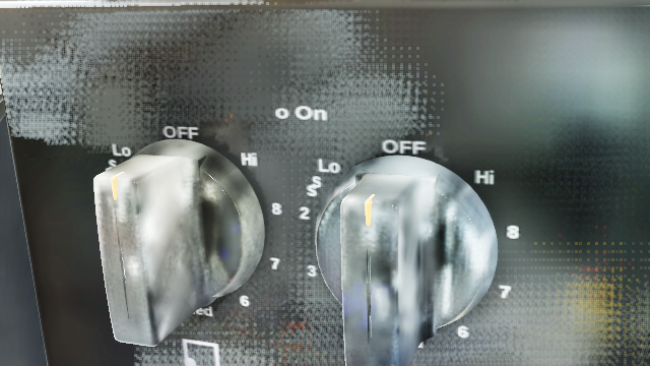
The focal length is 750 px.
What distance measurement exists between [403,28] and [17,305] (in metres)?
0.189

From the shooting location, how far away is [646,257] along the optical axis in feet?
0.670

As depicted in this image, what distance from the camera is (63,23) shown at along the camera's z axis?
0.243 metres

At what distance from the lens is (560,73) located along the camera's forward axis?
0.198 meters

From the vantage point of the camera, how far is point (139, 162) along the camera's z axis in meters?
0.222

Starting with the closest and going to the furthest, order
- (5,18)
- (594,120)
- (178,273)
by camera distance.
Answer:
(594,120) < (178,273) < (5,18)

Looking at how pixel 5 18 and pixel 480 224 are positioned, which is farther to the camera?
pixel 5 18

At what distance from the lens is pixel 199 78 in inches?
9.17

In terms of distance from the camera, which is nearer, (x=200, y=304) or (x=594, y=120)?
(x=594, y=120)

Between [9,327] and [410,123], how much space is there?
17.9 centimetres

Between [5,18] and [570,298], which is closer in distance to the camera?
[570,298]

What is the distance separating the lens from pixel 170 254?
0.224 m

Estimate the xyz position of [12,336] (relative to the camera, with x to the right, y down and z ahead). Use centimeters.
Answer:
(-12.1, 5.9, 29.2)

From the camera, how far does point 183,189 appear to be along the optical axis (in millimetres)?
229

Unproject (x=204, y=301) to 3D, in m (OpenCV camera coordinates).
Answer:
(-0.039, 0.038, 0.243)

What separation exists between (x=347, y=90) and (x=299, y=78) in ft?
0.050

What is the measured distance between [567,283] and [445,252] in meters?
0.036

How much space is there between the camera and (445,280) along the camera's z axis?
0.214 meters

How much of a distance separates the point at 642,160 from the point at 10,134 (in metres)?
0.204

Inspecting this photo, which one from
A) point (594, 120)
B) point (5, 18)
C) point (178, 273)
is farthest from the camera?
point (5, 18)

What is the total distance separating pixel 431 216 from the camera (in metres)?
0.209

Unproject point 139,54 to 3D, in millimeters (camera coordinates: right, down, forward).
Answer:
(-58, -40, 237)

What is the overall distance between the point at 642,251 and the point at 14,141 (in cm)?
20.6
